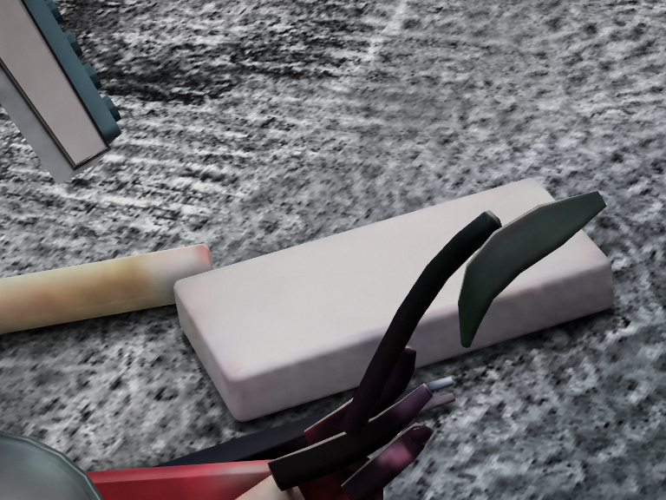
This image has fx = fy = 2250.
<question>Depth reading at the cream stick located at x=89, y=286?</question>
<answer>20.6 inches.</answer>
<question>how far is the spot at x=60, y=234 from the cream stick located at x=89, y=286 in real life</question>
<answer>1.8 inches.</answer>
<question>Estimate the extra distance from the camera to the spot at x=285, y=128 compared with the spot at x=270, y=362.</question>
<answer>4.4 inches.</answer>
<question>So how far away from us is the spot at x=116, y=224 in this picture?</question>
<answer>22.3 inches.</answer>
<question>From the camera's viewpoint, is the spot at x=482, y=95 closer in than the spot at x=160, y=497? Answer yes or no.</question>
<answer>No.</answer>
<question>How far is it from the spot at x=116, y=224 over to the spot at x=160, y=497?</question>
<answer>7.3 inches.</answer>
